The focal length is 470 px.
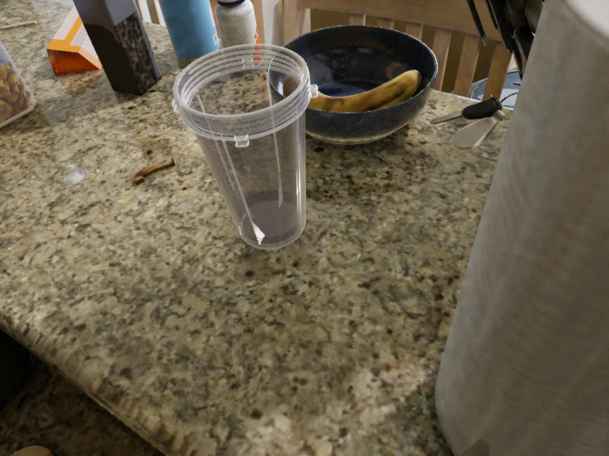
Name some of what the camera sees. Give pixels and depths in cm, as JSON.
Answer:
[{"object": "clear plastic container", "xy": [266, 179], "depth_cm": 35.6}]

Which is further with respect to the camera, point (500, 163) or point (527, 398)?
point (527, 398)

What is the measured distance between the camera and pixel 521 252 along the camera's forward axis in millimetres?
159

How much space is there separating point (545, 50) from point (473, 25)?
0.577 metres

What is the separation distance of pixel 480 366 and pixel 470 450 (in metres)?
0.083

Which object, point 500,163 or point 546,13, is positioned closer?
point 546,13

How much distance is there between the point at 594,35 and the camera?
107 millimetres

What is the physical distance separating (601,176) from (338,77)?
0.513m

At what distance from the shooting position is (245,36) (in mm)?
610

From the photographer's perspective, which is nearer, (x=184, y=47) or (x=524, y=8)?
(x=524, y=8)

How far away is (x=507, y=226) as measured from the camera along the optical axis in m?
0.165

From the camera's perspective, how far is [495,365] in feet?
0.671

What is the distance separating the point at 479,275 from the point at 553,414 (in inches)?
2.43

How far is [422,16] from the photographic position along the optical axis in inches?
26.28

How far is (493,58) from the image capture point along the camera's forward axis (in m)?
0.643

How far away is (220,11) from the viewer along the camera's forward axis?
592mm

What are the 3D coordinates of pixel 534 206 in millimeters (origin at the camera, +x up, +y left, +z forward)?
(7, -72, 145)

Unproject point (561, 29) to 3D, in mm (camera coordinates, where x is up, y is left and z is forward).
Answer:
(51, -65, 118)
